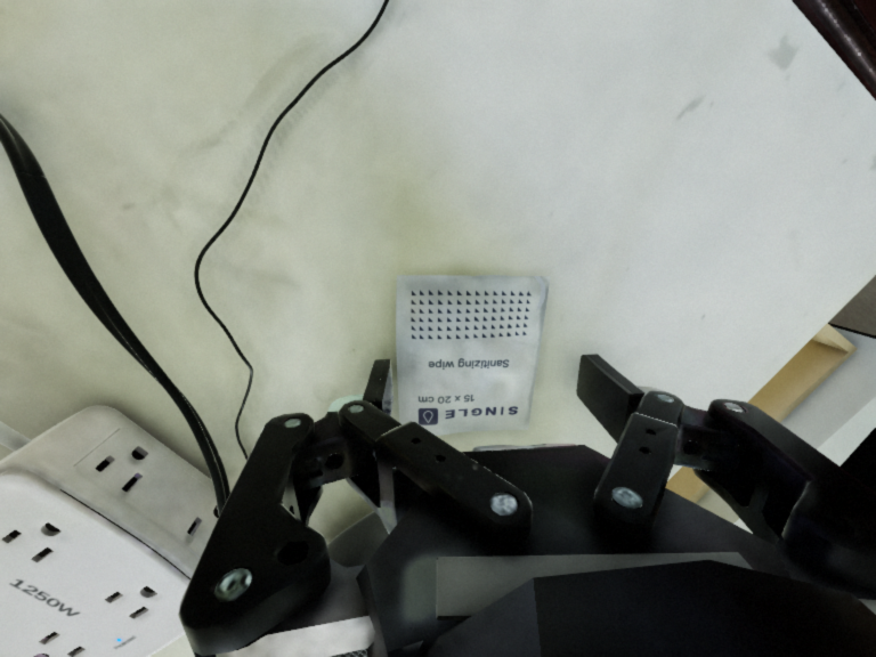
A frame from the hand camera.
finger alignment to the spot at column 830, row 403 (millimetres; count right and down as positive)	(+281, +68)
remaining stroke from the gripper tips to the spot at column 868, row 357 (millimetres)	68
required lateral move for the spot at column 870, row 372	right
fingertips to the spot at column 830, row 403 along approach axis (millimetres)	63
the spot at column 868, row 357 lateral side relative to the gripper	right
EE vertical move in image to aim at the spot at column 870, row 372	down
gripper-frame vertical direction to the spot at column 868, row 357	down
